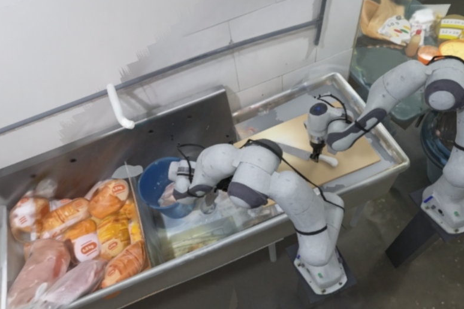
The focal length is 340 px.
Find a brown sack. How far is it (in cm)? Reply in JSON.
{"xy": [397, 0], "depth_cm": 221.0}
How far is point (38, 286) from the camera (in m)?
1.481
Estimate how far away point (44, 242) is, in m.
1.627
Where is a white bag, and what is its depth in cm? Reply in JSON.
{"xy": [430, 17], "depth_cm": 206.9}
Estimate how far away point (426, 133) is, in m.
1.953
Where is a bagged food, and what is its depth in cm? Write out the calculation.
Pixel: (29, 221)
Edges: (29, 197), (29, 242)
Size in pixels = 242 − 197 = 45 px
Actual size ≈ 21.9 cm
Depth = focal length × actual size / size in pixels = 340 × 21.9 / 45 = 165.5 cm
